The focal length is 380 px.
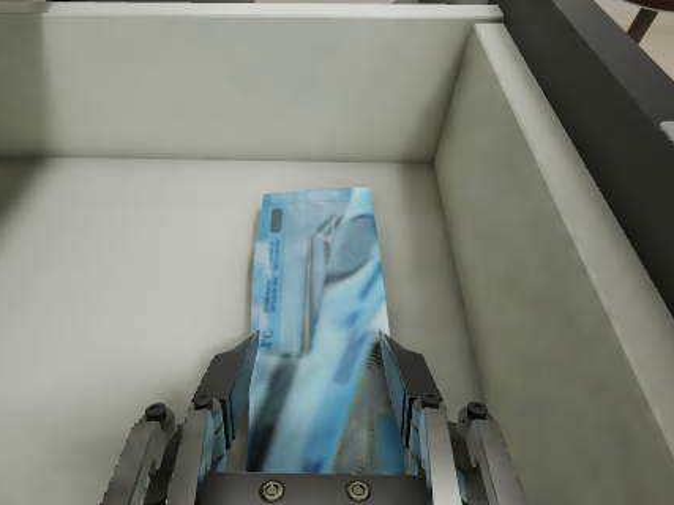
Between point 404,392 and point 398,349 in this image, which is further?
point 398,349

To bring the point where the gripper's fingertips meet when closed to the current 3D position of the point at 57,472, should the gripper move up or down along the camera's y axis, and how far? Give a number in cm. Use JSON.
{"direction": "down", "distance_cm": 5.8}

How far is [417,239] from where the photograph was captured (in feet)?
0.822

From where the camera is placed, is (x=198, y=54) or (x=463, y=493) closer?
(x=463, y=493)

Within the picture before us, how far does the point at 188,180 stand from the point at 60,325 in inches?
4.98

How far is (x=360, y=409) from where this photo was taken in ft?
0.529

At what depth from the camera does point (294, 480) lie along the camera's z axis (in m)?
0.090

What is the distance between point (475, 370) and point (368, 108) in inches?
6.94

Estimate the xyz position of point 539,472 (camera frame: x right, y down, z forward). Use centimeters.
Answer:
(7.2, 7.9, 14.0)

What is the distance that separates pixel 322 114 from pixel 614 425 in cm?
22.9

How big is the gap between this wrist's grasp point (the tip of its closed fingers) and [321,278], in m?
0.030

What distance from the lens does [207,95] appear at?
252 millimetres

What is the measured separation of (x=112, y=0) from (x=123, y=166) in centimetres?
11.2

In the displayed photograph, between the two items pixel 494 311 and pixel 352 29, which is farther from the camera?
pixel 352 29

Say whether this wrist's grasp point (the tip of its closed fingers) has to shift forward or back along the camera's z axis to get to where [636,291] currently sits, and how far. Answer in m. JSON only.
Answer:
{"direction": "back", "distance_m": 0.072}

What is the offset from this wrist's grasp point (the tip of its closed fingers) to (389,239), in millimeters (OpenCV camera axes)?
(42, -48, 67)

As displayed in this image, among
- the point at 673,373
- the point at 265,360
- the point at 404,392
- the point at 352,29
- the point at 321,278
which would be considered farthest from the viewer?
the point at 352,29

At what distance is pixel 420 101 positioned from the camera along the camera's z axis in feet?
0.840

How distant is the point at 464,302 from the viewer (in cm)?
22.0

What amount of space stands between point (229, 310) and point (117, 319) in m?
0.062

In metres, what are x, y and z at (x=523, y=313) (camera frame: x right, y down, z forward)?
(0.073, 0.024, 0.154)

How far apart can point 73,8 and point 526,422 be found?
1.027 feet

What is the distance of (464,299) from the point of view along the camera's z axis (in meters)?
0.220

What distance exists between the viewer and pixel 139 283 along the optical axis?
225 mm

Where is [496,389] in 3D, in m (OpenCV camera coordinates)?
(0.072, 0.062, 0.176)

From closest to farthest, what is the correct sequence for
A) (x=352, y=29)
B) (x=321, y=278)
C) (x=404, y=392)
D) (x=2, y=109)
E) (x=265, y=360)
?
(x=404, y=392) < (x=265, y=360) < (x=321, y=278) < (x=352, y=29) < (x=2, y=109)

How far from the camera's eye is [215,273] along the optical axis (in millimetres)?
231
